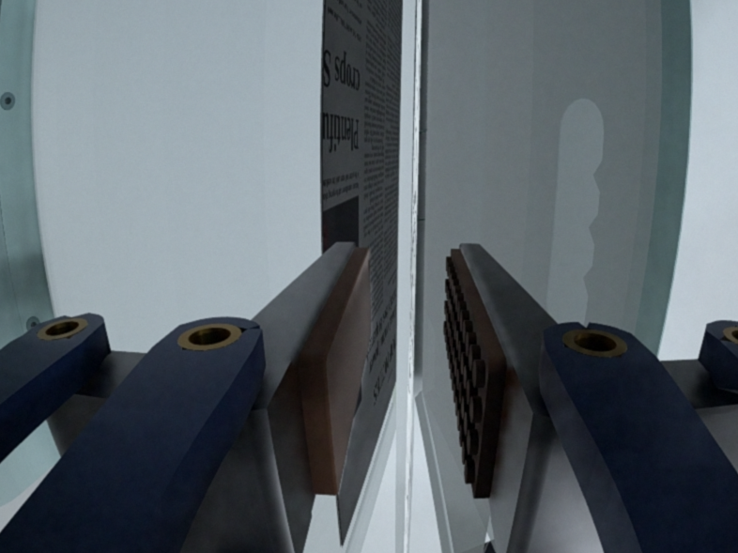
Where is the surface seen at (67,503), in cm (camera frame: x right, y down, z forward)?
(-1.6, 1.2, 1.9)

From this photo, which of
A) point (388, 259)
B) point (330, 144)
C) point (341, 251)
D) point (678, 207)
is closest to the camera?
point (341, 251)

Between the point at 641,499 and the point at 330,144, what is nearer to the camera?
the point at 641,499

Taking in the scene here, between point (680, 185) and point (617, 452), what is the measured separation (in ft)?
0.395

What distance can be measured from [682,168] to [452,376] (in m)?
0.094

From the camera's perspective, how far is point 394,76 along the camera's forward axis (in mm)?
246

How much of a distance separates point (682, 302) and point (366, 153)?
0.492 metres

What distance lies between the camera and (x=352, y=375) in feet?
0.232

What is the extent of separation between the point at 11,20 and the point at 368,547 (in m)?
0.528

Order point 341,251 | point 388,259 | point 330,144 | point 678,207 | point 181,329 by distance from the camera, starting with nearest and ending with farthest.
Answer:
1. point 181,329
2. point 341,251
3. point 678,207
4. point 330,144
5. point 388,259

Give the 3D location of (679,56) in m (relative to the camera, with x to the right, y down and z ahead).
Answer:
(0.087, -0.065, 0.102)

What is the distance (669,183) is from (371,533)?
416 mm

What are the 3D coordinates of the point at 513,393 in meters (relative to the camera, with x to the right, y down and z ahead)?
(0.014, 0.011, 0.043)

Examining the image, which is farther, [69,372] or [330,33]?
[330,33]

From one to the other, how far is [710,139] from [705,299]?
0.699 ft

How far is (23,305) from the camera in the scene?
9.48 inches

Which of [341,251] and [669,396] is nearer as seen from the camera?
[669,396]

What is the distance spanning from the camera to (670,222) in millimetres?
115

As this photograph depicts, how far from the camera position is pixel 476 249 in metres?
0.092

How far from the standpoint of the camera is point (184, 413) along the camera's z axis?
2.8 centimetres

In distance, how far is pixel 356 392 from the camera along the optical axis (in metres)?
0.075

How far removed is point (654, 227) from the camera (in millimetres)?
123

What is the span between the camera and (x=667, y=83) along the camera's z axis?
10.9cm
